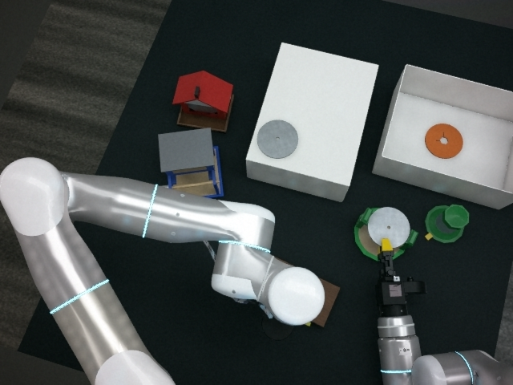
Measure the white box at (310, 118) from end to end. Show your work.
True span ≈ 39.6 cm
Endpoints: (293, 190), (327, 53)
Span in pixels = √((327 - 293)² + (190 - 53)²) = 141 px
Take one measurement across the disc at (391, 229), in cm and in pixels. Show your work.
True span ≈ 10.9 cm
Endpoints: (369, 218), (407, 237)
Span in pixels = √((407 - 369)² + (237 - 218)²) = 42 px
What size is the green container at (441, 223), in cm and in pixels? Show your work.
True span ≈ 10.8 cm
Endpoints: (446, 205), (446, 243)
Span in pixels = 243 - 205 = 38 px
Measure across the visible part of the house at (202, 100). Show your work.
True span ≈ 17.7 cm
Endpoints: (174, 94), (231, 107)
Span in pixels = √((231 - 174)² + (107 - 94)²) = 58 px
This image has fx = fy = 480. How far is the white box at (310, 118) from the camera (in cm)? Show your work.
Distance from the camera = focal length × true span / span in pixels = 480 × 39.6 / 141 = 134.8 cm
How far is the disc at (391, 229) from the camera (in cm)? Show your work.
Distance from the camera = focal length × true span / span in pixels = 480 × 10.9 / 42 = 124.6 cm
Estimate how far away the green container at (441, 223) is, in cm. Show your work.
Distance from the camera = focal length × true span / span in pixels = 480 × 10.8 / 38 = 136.4 cm
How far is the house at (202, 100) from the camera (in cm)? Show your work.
Distance from the camera = focal length × true span / span in pixels = 480 × 17.7 / 58 = 146.5 cm
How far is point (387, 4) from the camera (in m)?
1.572
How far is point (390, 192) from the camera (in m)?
1.396
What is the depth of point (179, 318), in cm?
131.1
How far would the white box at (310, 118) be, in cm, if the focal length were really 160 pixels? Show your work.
Distance from the camera = focal length × true span / span in pixels = 160 × 39.6 / 141 = 44.9 cm
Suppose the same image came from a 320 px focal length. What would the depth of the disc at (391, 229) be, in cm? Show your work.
Distance from the camera = focal length × true span / span in pixels = 320 × 10.9 / 42 = 83.0 cm
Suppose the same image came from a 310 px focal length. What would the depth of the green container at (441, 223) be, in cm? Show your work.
Distance from the camera = focal length × true span / span in pixels = 310 × 10.8 / 38 = 88.1 cm
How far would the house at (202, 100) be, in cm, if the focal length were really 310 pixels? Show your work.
Distance from the camera = focal length × true span / span in pixels = 310 × 17.7 / 58 = 94.6 cm
